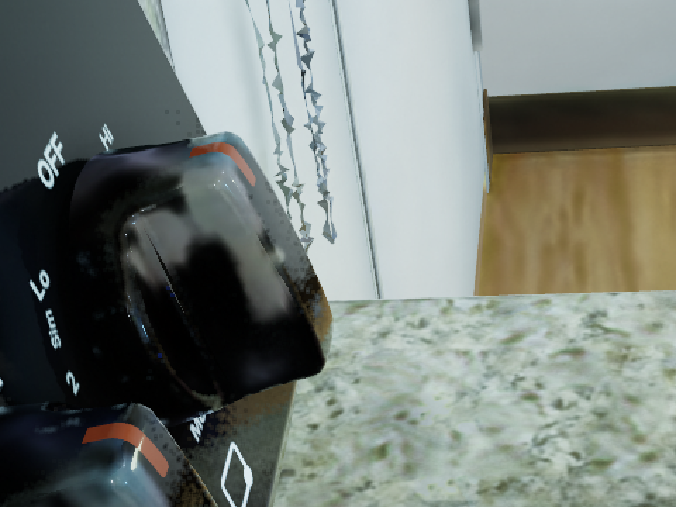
The distance between the lens and the point at (614, 357) is sixty-eight centimetres.
From the viewpoint of this photo, the point at (371, 306) is seventy-three centimetres away.
Looking at the point at (254, 107) and the point at (195, 373), the one further back is the point at (254, 107).
Going straight from the point at (196, 259) to the point at (614, 357) covers forty-three centimetres.
The camera sees the point at (196, 259) at a depth of twenty-seven centimetres.
From where the picture was taken, the point at (376, 82) is about one hundred twenty-eight centimetres away.
